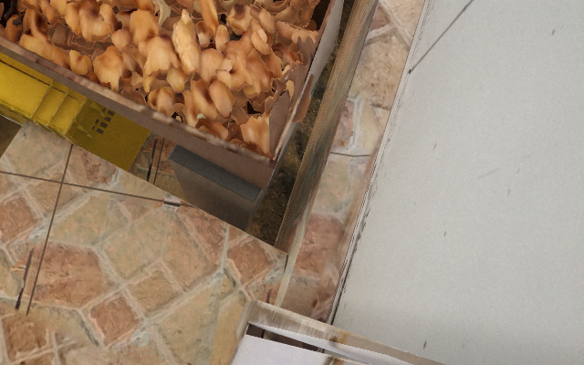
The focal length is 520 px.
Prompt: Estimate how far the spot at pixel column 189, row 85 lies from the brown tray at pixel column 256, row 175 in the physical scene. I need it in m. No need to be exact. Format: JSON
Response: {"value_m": 0.15}

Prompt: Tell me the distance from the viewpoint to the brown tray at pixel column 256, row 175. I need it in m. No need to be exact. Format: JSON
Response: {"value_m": 0.72}

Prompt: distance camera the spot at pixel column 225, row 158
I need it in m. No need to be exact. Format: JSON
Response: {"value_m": 0.70}

